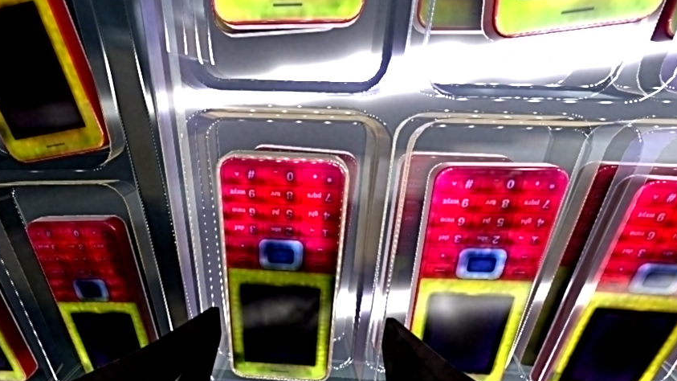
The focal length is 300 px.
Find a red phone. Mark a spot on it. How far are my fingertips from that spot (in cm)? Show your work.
Where the fingertips would meet: pixel (301, 327), depth ≈ 11.2 cm
Red phone: pixel (286, 226), depth ≈ 13.0 cm
Ahead = object depth - fingertip depth = 13.0 - 11.2 = 1.8 cm
Right of the fingertips ≈ -0.7 cm
Down from the fingertips ≈ -3.7 cm
Straight-line distance = √(ahead² + right² + down²) = √(1.8² + (-0.7)² + (-3.7)²) = 4.2 cm
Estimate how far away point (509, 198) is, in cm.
12.1
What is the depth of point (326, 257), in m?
0.135
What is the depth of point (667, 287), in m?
0.132
